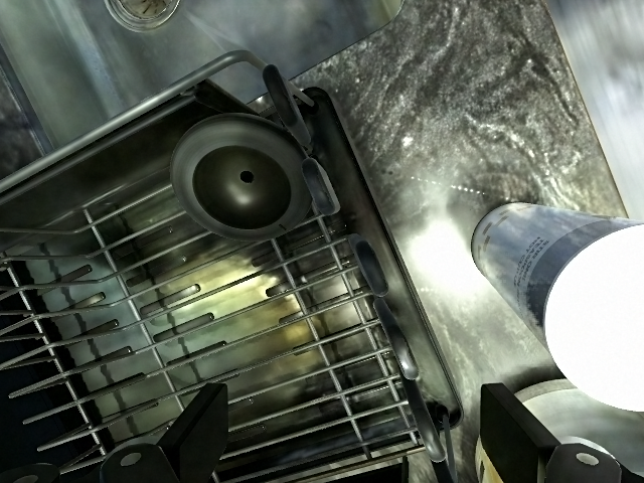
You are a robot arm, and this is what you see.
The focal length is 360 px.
[INFO] the small lid at (252, 186) depth from viewpoint: 24.9 cm.
[INFO] nearest pick (the surface at (357, 366), the surface at (578, 243)): The surface at (578, 243).
[INFO] measured distance the small lid at (252, 186) to the surface at (479, 177): 18.9 cm.
[INFO] front-most of the surface at (479, 177), the surface at (262, 221): The surface at (262, 221).
[INFO] the surface at (3, 354) distance from viewpoint: 33.6 cm.
[INFO] the surface at (180, 236) observed depth: 35.6 cm.
